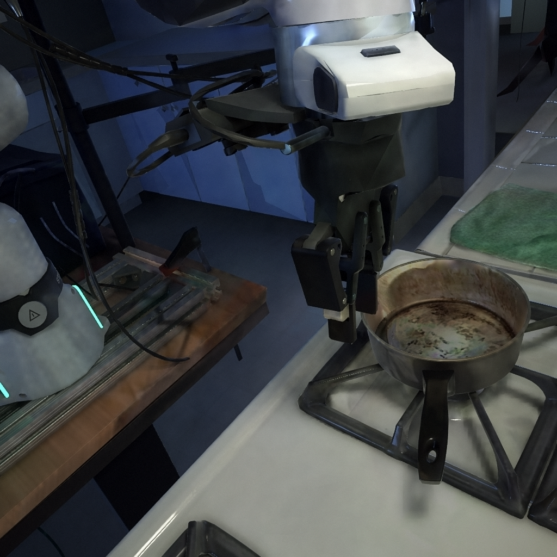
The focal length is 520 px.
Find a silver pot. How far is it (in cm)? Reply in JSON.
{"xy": [418, 327], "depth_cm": 57.0}
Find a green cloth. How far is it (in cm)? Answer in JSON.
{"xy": [505, 221], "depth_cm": 73.1}
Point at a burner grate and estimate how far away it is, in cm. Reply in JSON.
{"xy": [530, 470], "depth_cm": 43.8}
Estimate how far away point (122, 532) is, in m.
1.489
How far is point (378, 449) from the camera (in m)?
0.488
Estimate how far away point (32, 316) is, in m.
0.625
